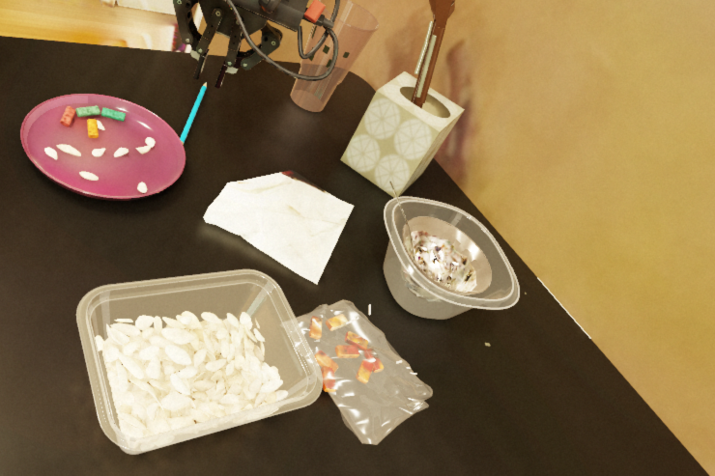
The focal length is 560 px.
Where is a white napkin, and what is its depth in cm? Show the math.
Location: (262, 219)
Edge pixels: (227, 183), (335, 244)
Apparent size = sqrt((335 - 227)^2 + (244 - 183)^2) = 124 px
Actual size: about 15.8 cm
Distance from the camera = focal length * actual size / apparent size = 560 * 15.8 / 124 = 71.4 cm
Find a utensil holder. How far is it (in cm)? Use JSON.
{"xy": [386, 138], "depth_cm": 80.8}
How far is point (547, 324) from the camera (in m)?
0.761
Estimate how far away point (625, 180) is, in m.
0.732
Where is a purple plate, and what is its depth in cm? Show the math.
Location: (48, 115)
Edge pixels: (21, 127), (184, 167)
Apparent size = sqrt((184 - 21)^2 + (167 - 127)^2) = 168 px
Actual size: about 18.9 cm
Distance from the camera = focal length * actual size / apparent size = 560 * 18.9 / 168 = 63.0 cm
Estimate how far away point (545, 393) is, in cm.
66.4
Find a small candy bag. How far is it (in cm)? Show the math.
Location: (369, 378)
Edge pixels: (307, 313), (401, 421)
Apparent size = sqrt((401 - 307)^2 + (421 - 313)^2) = 143 px
Actual size: about 13.9 cm
Distance from the camera = focal length * actual size / apparent size = 560 * 13.9 / 143 = 54.4 cm
